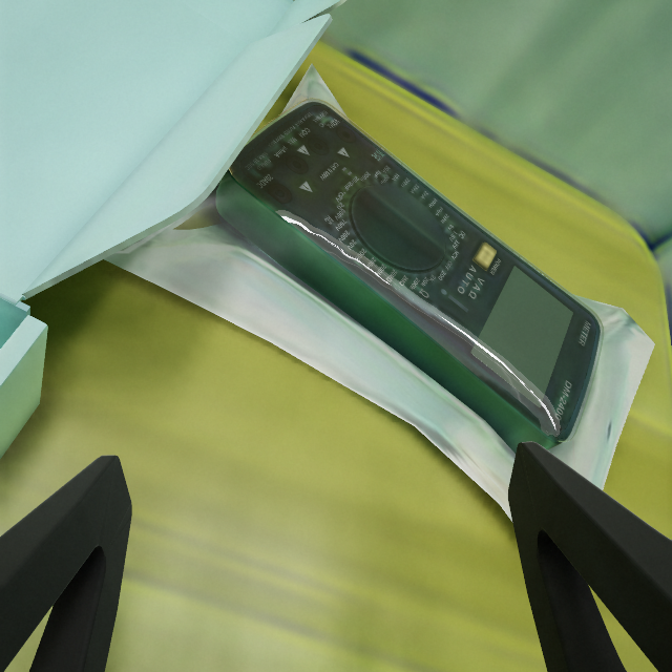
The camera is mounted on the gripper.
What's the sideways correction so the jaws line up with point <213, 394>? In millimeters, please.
35 to the left
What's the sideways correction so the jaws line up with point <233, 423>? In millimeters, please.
29 to the left
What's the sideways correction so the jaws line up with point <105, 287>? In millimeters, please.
72 to the left
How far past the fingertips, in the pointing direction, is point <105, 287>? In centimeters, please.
10.9
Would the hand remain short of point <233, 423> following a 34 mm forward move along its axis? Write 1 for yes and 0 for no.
1
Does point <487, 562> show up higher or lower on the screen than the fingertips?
lower
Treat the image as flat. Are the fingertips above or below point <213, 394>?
below
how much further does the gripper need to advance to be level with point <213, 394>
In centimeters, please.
8.7
